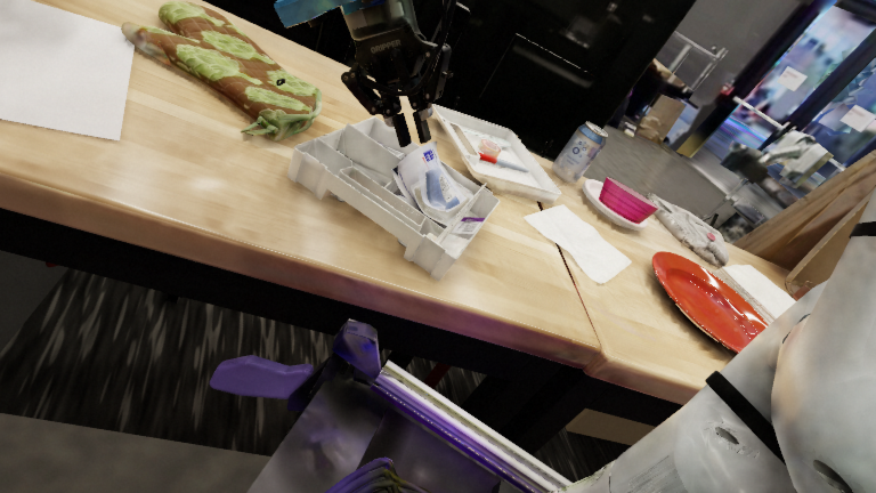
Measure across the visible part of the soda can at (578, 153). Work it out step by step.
True size ≈ 13.5 cm
Edges: (560, 180), (598, 126)
Apparent size = √((598 - 560)² + (180 - 126)²) = 66 px
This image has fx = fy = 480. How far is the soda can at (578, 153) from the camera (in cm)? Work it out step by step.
Depth = focal length · true size / apparent size = 480 · 13.5 / 66 = 98.2 cm
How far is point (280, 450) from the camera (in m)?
0.469
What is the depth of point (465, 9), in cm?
125.7
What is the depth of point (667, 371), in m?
0.638
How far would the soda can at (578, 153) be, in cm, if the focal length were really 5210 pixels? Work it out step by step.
Depth = focal length · true size / apparent size = 5210 · 13.5 / 66 = 1065.7 cm
